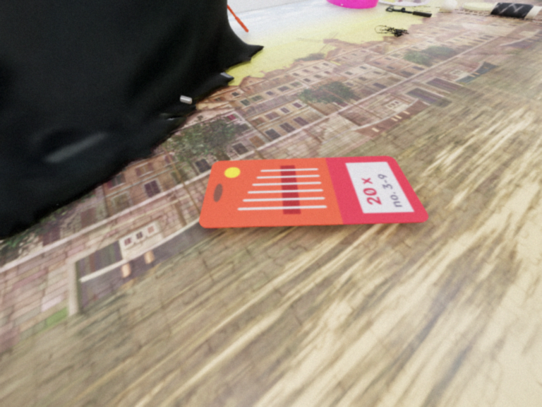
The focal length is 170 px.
Q1. The pale yellow disc seen at x=478, y=7 or the red needle pack seen at x=250, y=205, which one's closer?
A1. Of the red needle pack seen at x=250, y=205 and the pale yellow disc seen at x=478, y=7, nearest the camera position is the red needle pack.

Q2. Not the pixel distance, the real one: how far is the red needle pack seen at x=250, y=205 from the pale yellow disc seen at x=478, y=7 in metres?
A2. Measured point to point, the red needle pack seen at x=250, y=205 and the pale yellow disc seen at x=478, y=7 are 0.51 metres apart.

Q3. Along the viewing direction, how far away is the black thread spool seen at x=517, y=10 in metres?
A3. The estimated depth of the black thread spool seen at x=517, y=10 from the camera is 0.25 metres.

Q4. How far back from the lens is point x=47, y=180 in metres?
A4. Looking through the camera, point x=47, y=180 is about 0.09 metres away.

Q5. Find the depth of point x=410, y=151. (in metres)
A5. Point x=410, y=151 is at a depth of 0.10 metres.

Q6. Report the point-to-point distance between point x=273, y=297 and the black thread spool seen at x=517, y=10. (in metres)
A6. Taking depth into account, point x=273, y=297 and the black thread spool seen at x=517, y=10 are 0.50 metres apart.

Q7. Please verify whether the lens is less than 0.052 metres from point x=229, y=158. True or false?
A7. False

Q8. Give the depth of point x=273, y=297 relative to the camera. (in metres)
A8. In this image, the depth of point x=273, y=297 is roughly 0.06 metres.

